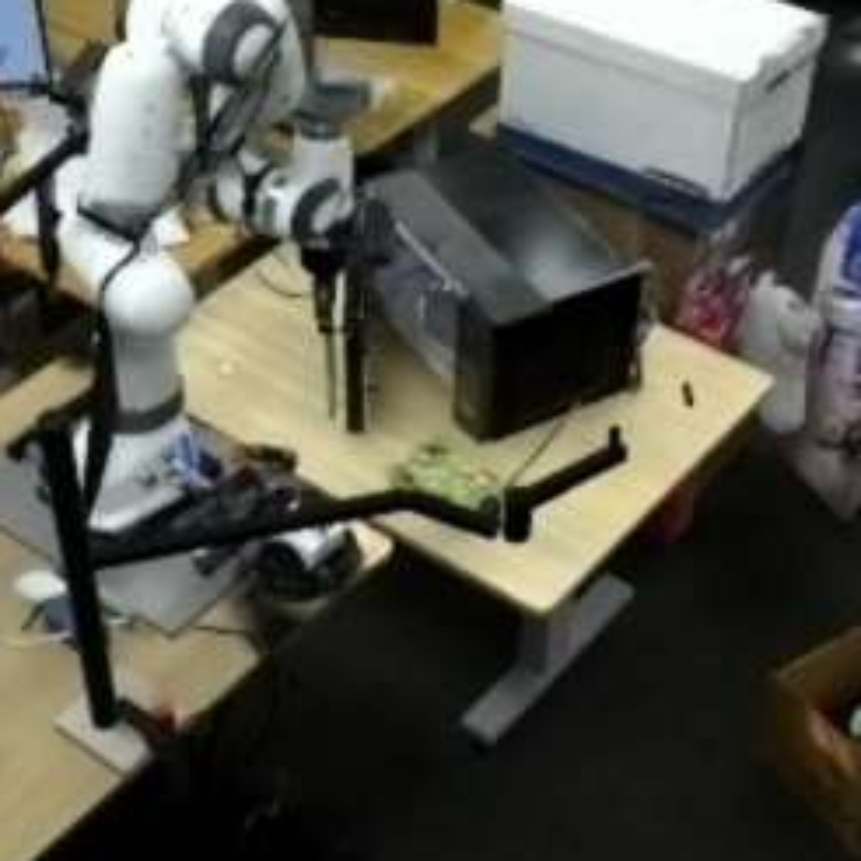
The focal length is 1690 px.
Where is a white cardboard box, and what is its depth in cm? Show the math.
Location: (729, 148)
Opposite edges: (497, 107), (800, 124)
Apparent span = sqrt((800 - 497)^2 + (124 - 107)^2) = 303 px
Physical span: about 56.8 cm
Depth = focal length * physical span / apparent span = 1690 * 56.8 / 303 = 316.8 cm
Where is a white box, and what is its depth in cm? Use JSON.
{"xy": [607, 12], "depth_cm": 308.6}
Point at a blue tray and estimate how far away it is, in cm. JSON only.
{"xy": [687, 211], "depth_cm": 307.7}
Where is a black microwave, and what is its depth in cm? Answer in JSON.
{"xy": [526, 243], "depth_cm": 271.3}
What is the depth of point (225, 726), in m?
3.188
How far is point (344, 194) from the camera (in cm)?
242.9
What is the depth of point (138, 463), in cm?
229.5
